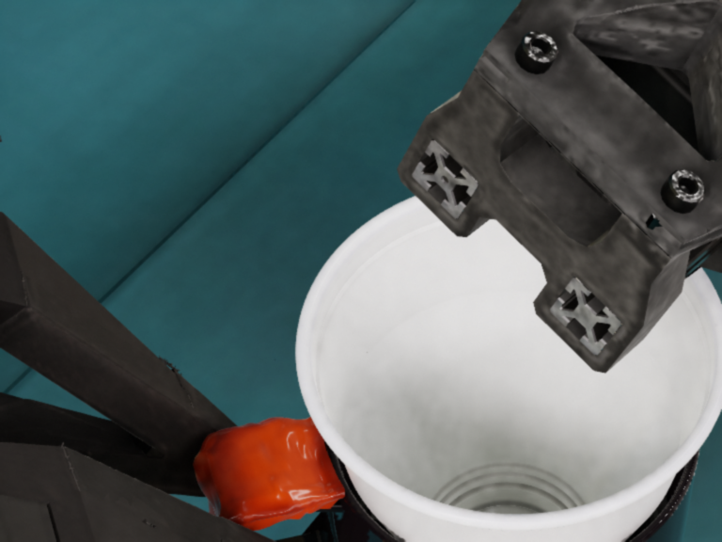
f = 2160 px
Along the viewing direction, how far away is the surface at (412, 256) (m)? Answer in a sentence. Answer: The surface at (412, 256) lies at roughly 0.431 m from the camera.
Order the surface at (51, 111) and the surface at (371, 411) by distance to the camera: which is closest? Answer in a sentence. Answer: In the comparison between the surface at (51, 111) and the surface at (371, 411), the closer to the camera is the surface at (371, 411).
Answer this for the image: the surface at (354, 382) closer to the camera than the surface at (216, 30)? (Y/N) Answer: Y.
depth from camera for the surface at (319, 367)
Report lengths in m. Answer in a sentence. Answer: The surface at (319, 367) has a depth from the camera of 0.409 m.
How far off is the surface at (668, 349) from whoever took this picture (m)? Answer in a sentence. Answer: The camera is separated from the surface at (668, 349) by 0.425 m.
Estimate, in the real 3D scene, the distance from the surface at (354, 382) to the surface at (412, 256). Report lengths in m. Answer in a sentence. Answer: The straight-line distance between the surface at (354, 382) and the surface at (412, 256) is 0.028 m.
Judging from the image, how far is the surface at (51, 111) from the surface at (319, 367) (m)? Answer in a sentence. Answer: The surface at (51, 111) and the surface at (319, 367) sit about 0.357 m from each other.
